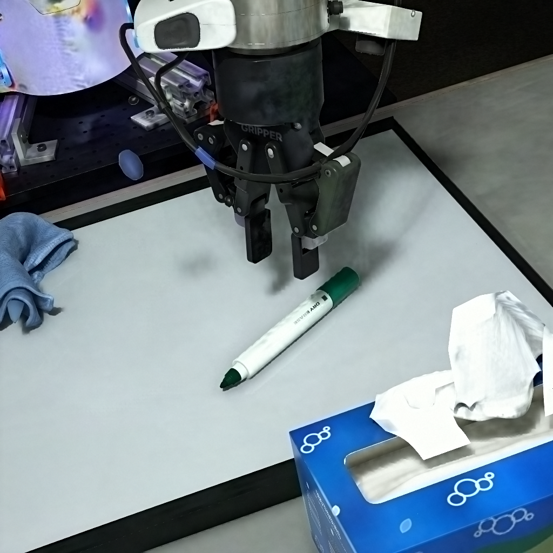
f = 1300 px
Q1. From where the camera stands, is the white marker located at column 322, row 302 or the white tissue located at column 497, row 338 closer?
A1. The white tissue, it seems.

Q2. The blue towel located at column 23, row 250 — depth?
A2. The camera is 1.131 m from the blue towel located at column 23, row 250.

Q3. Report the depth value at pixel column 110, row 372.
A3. Approximately 1.001 m.

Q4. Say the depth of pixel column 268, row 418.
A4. About 0.924 m.

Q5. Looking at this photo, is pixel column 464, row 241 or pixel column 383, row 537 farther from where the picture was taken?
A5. Pixel column 464, row 241 sits farther back.

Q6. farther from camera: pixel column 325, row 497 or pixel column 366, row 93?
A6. Pixel column 366, row 93 is deeper.

